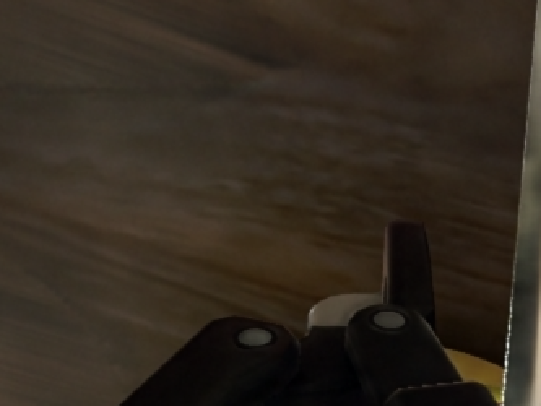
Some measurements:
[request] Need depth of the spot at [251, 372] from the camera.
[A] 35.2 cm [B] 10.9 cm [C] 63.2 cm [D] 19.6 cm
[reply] [B] 10.9 cm
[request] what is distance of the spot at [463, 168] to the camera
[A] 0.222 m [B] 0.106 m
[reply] [A] 0.222 m
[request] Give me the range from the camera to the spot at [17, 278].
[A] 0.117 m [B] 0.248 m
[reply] [B] 0.248 m
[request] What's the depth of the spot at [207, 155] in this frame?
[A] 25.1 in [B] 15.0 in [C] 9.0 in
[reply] [C] 9.0 in
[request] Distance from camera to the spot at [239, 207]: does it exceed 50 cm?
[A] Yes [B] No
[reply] [B] No
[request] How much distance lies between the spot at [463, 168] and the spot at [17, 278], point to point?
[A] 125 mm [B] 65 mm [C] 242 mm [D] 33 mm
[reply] [A] 125 mm
